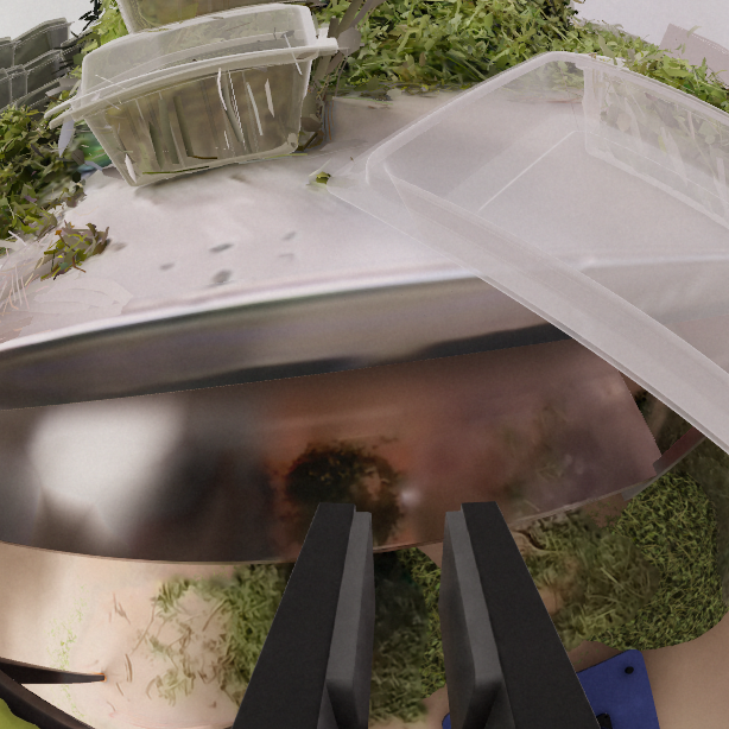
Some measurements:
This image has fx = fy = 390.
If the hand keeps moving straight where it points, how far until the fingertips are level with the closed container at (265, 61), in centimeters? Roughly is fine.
about 5cm
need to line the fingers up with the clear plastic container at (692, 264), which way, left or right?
right
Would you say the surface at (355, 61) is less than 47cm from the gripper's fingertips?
yes
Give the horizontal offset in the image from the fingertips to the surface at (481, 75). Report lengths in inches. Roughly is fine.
right 2in
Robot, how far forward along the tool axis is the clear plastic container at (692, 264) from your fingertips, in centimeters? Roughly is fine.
about 2cm
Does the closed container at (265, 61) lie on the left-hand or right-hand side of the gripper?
left
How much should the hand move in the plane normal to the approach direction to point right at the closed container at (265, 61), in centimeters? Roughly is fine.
left 4cm, up 12cm
